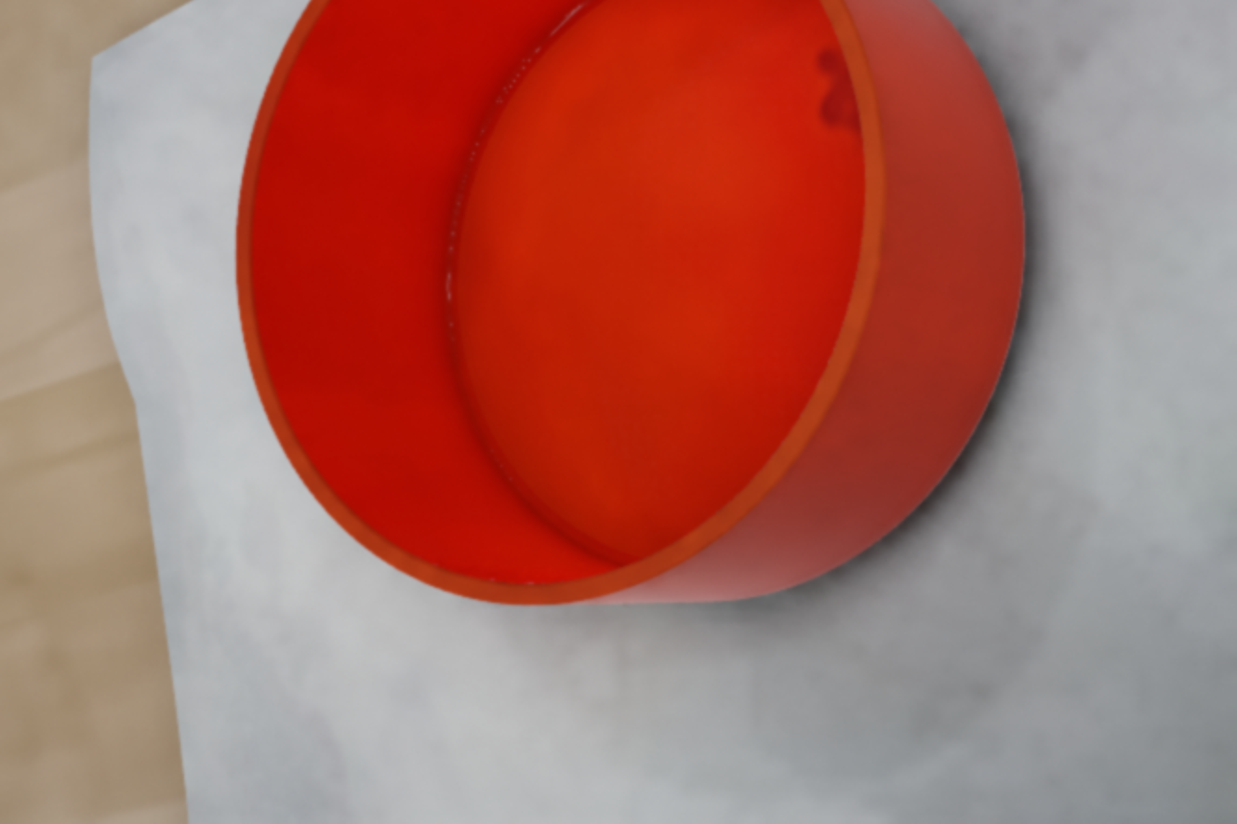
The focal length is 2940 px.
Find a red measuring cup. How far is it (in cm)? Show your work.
Pixel: (661, 343)
Opposite edges: (236, 276), (1008, 129)
Span in the image = √((1008 - 236)² + (276 - 129)²) = 786 px
Physical span ≈ 7.8 cm
Depth = focal length × physical span / span in the image = 2940 × 7.8 / 786 = 29.2 cm
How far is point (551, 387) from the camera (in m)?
0.311
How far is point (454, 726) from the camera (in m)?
0.317
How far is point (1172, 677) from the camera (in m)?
0.273
